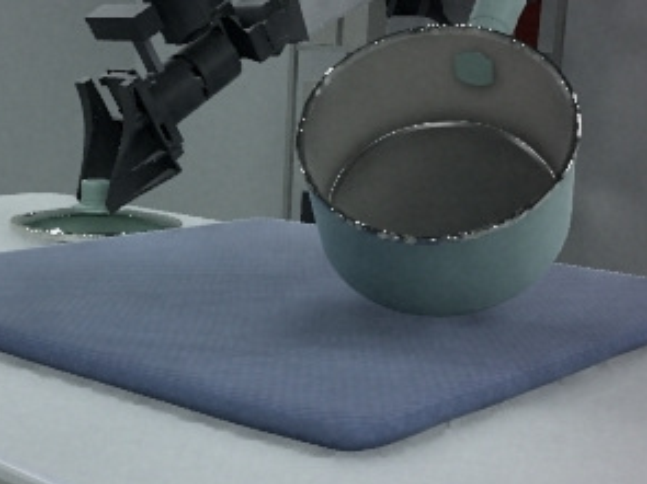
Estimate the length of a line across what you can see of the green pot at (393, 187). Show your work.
True size ≈ 18.8 cm
Opposite edges: (396, 33), (499, 304)
Apparent size = sqrt((499 - 396)^2 + (304 - 33)^2) = 290 px
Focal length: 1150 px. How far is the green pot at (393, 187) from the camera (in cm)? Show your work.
Depth = focal length * true size / apparent size = 1150 * 18.8 / 290 = 74.6 cm
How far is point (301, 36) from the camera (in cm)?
118.3
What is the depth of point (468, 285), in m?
0.697
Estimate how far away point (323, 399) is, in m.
0.548
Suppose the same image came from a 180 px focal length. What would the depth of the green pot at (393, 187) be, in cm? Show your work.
Depth = focal length * true size / apparent size = 180 * 18.8 / 290 = 11.7 cm
